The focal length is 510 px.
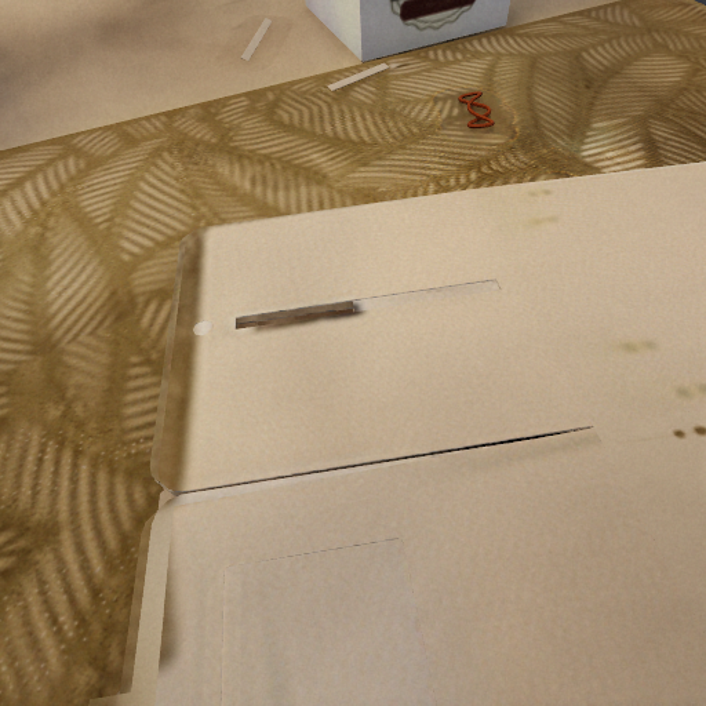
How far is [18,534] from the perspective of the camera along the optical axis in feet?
0.466

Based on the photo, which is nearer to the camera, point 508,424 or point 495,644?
point 495,644

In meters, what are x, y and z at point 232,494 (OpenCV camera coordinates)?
(-0.026, 0.031, 0.110)

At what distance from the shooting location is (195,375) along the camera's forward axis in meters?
0.132

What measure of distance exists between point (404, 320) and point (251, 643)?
0.085 meters

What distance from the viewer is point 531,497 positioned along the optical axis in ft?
0.345

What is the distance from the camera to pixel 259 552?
101mm

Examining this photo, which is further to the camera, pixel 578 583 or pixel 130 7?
pixel 130 7

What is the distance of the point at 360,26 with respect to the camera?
29.4 centimetres

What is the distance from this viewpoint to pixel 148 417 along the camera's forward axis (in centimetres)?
16.3

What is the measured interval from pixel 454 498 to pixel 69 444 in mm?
121

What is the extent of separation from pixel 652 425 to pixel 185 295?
128 mm

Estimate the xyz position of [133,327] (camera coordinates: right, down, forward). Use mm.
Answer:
(-80, -9, 186)

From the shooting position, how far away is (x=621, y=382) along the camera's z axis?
0.402ft

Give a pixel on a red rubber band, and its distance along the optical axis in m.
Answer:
(470, 126), 0.255 m

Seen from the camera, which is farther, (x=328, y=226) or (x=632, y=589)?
(x=328, y=226)

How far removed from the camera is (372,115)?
269 mm

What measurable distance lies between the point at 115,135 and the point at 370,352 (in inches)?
8.53
